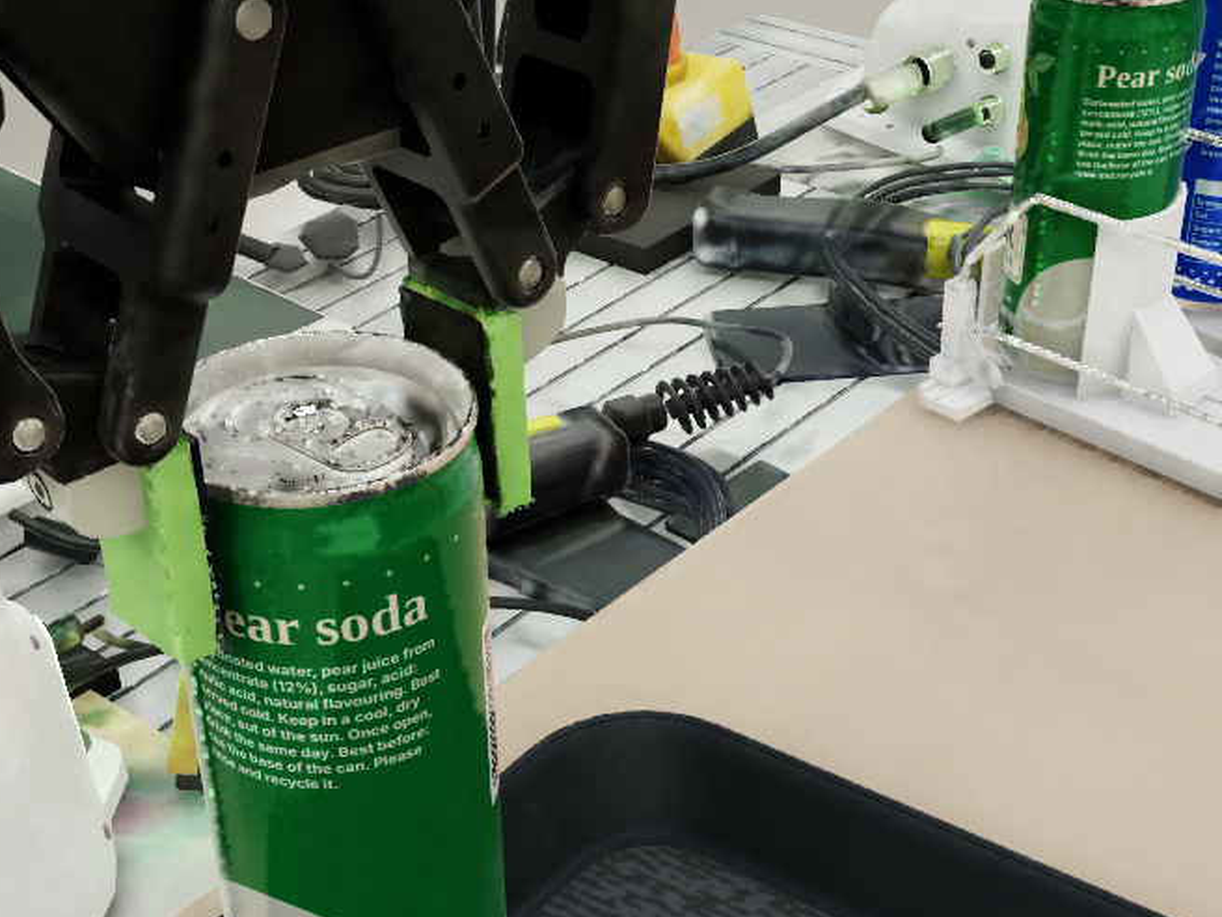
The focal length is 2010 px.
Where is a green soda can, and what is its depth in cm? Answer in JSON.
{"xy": [326, 889], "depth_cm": 33.9}
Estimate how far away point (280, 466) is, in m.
0.307
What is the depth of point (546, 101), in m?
0.333
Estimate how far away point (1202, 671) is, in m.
0.556
